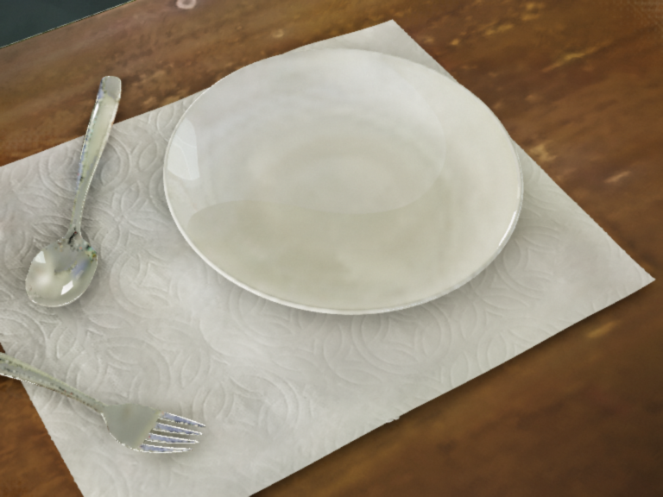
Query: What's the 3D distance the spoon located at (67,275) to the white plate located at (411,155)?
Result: 231mm.
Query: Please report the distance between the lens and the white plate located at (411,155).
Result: 755mm.
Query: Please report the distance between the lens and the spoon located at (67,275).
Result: 688mm.
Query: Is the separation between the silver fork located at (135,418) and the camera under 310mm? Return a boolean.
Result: False
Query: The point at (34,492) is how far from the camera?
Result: 603mm.
